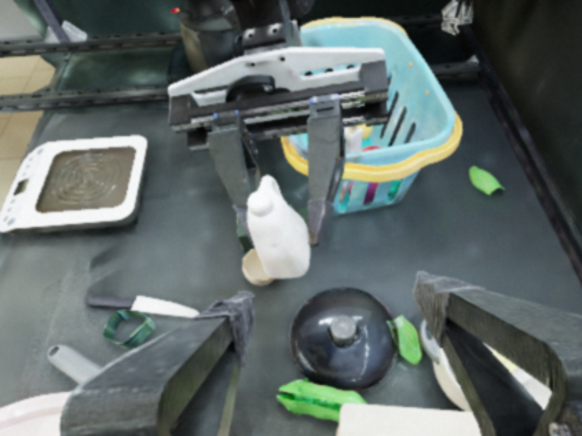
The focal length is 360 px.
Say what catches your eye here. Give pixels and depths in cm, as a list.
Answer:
- green ring [112,322]: 40.1 cm
- toy paring knife [171,307]: 41.4 cm

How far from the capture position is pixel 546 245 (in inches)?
16.87

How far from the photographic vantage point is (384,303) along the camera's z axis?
0.399 m

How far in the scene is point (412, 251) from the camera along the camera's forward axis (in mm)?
441

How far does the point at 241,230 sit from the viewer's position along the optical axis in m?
0.437

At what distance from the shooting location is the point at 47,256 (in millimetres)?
484

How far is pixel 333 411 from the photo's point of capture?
0.308m

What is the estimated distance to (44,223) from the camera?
0.475m

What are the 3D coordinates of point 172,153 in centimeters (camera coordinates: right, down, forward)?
(-17.4, -8.5, 59.0)

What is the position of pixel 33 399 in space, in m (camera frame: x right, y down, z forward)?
(-0.255, 0.186, 0.355)

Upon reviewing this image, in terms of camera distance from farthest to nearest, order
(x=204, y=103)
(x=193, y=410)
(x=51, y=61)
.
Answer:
1. (x=51, y=61)
2. (x=204, y=103)
3. (x=193, y=410)

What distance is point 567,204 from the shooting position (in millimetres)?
444

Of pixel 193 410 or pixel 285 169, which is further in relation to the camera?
pixel 285 169

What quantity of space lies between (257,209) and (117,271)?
0.348 metres

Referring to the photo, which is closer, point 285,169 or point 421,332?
point 421,332

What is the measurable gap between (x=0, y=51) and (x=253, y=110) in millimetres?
771

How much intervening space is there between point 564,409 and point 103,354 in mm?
434

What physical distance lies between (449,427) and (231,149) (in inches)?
9.31
